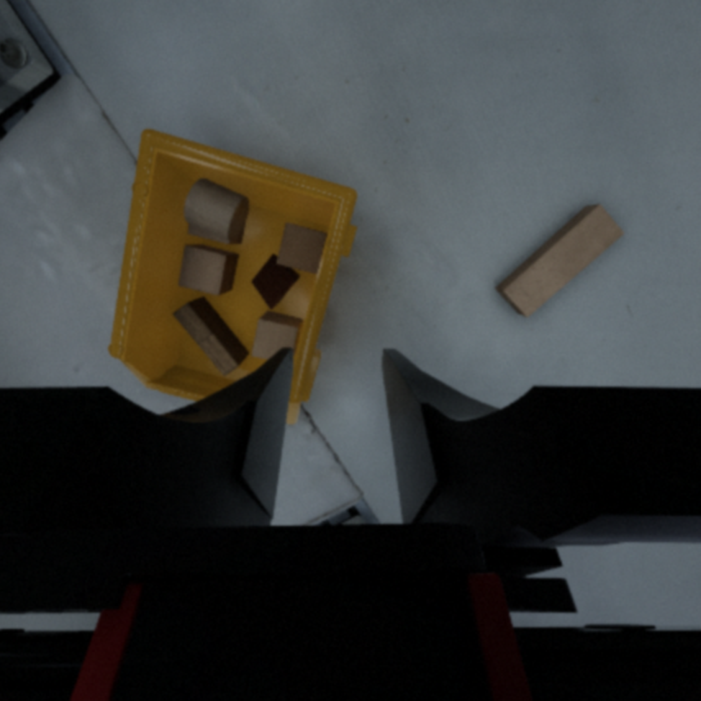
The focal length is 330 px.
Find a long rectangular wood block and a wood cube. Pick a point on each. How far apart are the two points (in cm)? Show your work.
Long rectangular wood block: pixel (560, 269), depth ≈ 24.7 cm
Wood cube: pixel (210, 266), depth ≈ 23.3 cm
Gap across the image ≈ 25.7 cm
Depth gap = 24.7 − 23.3 = 1.4 cm
Distance = √(gap across the image² + depth gap²) = √(25.7² + 1.4²) = 25.7 cm
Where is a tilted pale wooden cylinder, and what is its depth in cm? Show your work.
Position in the image: (205, 197)
Edges: (206, 230), (225, 187)
Size in pixels = √((225 − 206)² + (230 − 187)²) = 47 px
Actual size ≈ 2.9 cm
Distance from the camera = focal length × actual size ÷ size in pixels = 330 × 2.9 ÷ 47 = 20.4 cm
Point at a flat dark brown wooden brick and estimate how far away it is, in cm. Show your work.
Position in the image: (225, 352)
Edges: (186, 303), (238, 366)
Size in pixels = √((238 − 186)² + (366 − 303)²) = 82 px
Actual size ≈ 5.9 cm
Distance from the camera = focal length × actual size ÷ size in pixels = 330 × 5.9 ÷ 82 = 23.7 cm
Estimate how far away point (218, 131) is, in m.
0.25
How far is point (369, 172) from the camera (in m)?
0.25
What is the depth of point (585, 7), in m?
0.23
